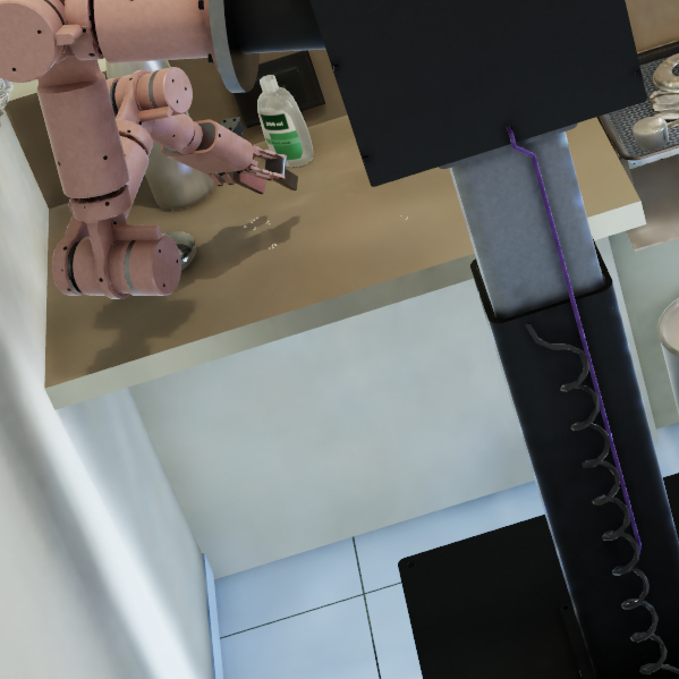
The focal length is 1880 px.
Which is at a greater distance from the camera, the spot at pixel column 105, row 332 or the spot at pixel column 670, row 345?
The more distant is the spot at pixel column 670, row 345.

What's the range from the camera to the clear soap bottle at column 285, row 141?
266 cm, roughly.

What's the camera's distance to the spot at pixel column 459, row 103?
About 185 cm.

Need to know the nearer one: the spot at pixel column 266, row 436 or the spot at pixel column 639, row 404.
The closer one is the spot at pixel column 639, row 404.

